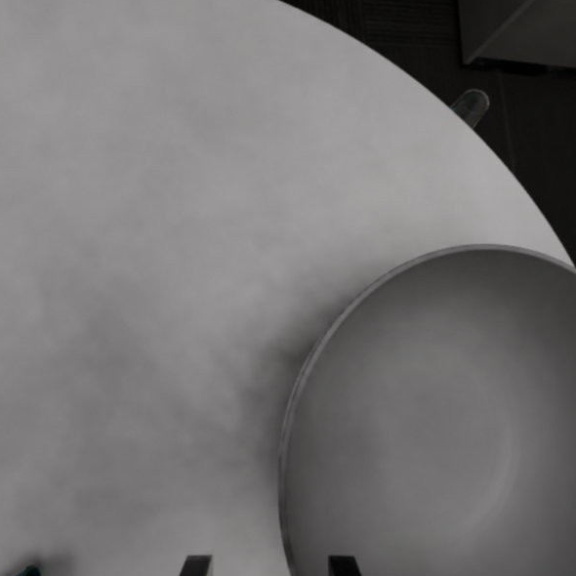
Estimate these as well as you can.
1. Find which of point (409,21) and point (334,60) lies farther from the camera.
Point (409,21)
2. i need the depth for point (241,141)
Roughly 21.8 cm
3. am i right that point (246,460) is further from camera than point (416,106)
(Y/N)
N
